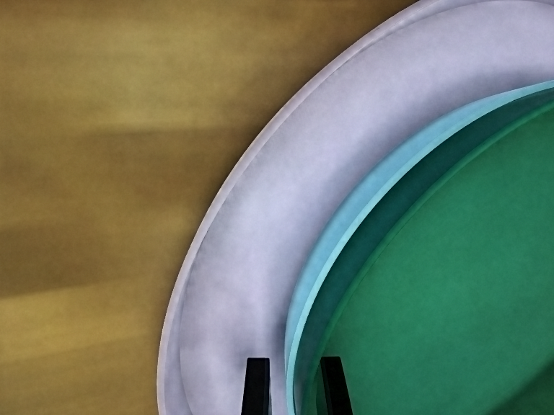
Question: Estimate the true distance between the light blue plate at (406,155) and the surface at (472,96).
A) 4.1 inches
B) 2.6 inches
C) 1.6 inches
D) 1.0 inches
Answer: C

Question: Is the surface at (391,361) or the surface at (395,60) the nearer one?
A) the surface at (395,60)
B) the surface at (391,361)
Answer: A

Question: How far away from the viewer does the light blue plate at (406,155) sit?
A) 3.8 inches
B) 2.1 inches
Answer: A

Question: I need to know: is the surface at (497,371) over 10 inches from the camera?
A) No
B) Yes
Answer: A

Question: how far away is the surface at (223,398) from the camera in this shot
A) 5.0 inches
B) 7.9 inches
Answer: A

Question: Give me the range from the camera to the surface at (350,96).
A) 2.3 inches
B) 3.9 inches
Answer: B

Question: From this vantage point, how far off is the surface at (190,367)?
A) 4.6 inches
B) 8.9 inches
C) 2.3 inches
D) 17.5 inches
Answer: A

